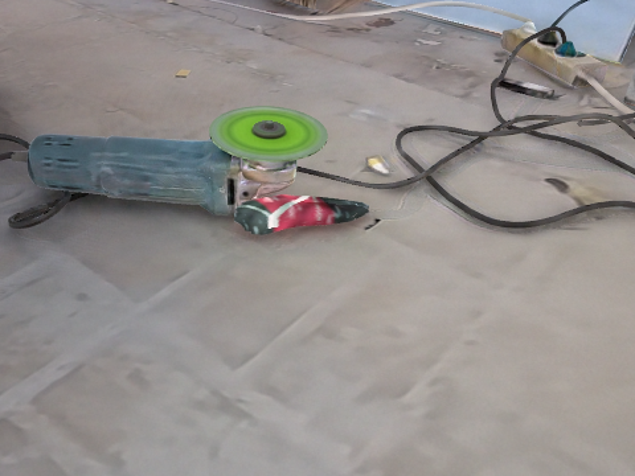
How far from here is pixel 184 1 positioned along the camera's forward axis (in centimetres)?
117.8

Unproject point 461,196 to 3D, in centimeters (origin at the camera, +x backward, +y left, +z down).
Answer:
(-66.9, -15.0, -4.4)

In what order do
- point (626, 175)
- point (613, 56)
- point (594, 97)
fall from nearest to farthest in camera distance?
point (626, 175) → point (594, 97) → point (613, 56)

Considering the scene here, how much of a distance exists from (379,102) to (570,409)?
1.674 feet

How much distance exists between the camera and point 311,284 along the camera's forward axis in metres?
0.540

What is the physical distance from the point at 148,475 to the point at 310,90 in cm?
60.2

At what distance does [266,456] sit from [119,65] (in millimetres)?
685

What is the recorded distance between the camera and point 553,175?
716mm

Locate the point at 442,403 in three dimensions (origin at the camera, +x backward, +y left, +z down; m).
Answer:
(-0.445, -0.087, 0.116)

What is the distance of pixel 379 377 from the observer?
0.461m

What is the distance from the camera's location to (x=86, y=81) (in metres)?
0.861

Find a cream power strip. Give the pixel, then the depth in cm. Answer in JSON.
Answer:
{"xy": [547, 58], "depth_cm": 96.8}

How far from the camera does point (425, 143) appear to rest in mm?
762

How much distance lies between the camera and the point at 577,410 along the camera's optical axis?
0.447 meters

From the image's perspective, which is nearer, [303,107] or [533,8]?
[303,107]

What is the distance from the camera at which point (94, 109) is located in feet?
2.604

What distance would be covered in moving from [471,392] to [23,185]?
18.84 inches

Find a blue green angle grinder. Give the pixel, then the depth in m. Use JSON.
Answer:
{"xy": [246, 161], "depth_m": 0.598}

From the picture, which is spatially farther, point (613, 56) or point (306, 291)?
point (613, 56)
